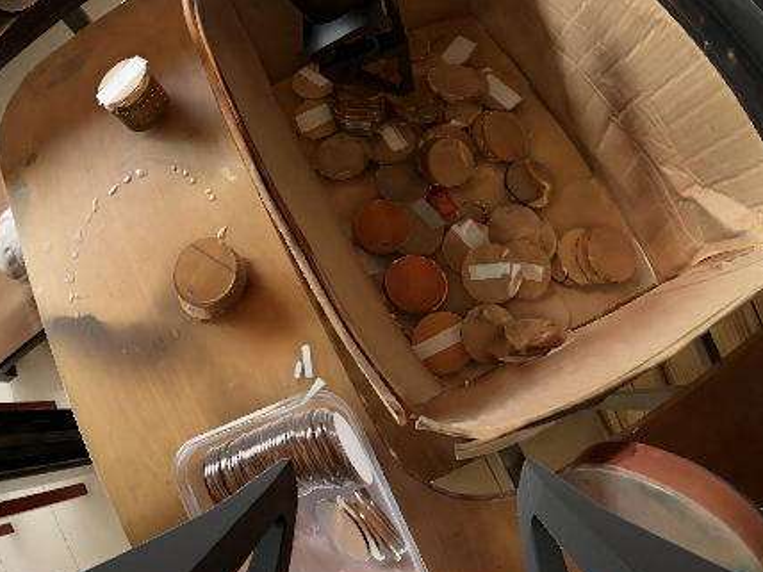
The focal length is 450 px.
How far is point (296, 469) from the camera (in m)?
0.25
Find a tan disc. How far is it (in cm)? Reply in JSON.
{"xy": [612, 243], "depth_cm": 35.6}
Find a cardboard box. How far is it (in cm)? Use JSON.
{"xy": [560, 9], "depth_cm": 27.8}
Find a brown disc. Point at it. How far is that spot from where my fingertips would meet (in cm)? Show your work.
Where the fingertips would meet: pixel (408, 479), depth ≈ 11.3 cm
Brown disc: pixel (478, 335), depth ≈ 35.1 cm
Ahead = object depth - fingertip depth = 35.1 - 11.3 = 23.8 cm
Right of the fingertips ≈ 6.4 cm
Down from the fingertips ≈ -4.0 cm
Straight-line distance = sqrt(ahead^2 + right^2 + down^2) = sqrt(23.8^2 + 6.4^2 + (-4.0)^2) = 25.0 cm
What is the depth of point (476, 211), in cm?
37.7
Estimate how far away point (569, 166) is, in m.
0.38
